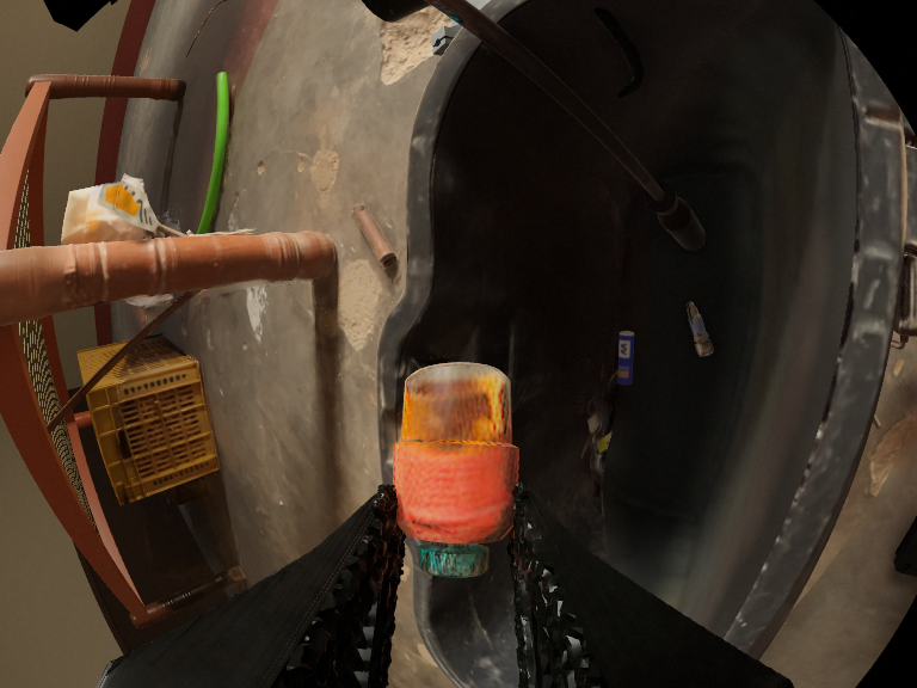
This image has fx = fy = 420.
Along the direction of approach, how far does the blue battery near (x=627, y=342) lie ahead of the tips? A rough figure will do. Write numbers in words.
eleven inches
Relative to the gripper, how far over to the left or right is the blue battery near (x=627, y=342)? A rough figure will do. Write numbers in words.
six inches to the right
